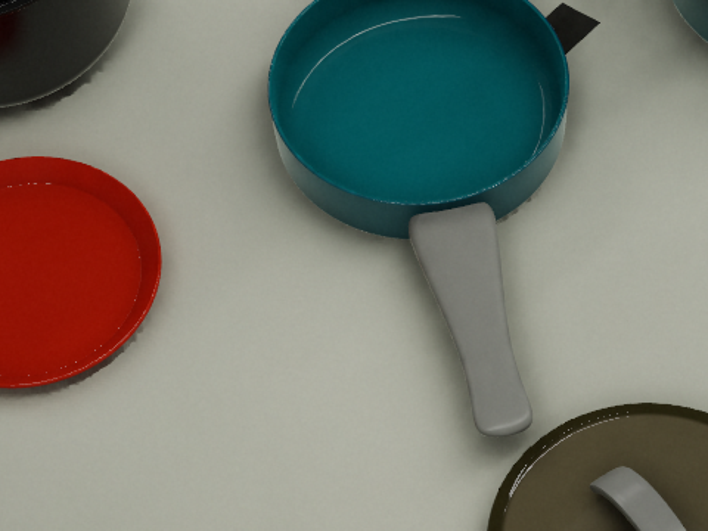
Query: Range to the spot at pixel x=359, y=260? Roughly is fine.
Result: 111 cm
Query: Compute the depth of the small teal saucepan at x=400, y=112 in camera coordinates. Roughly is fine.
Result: 115 cm
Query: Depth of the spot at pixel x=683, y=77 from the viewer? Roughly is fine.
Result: 115 cm
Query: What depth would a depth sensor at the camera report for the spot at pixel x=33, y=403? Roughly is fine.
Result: 108 cm
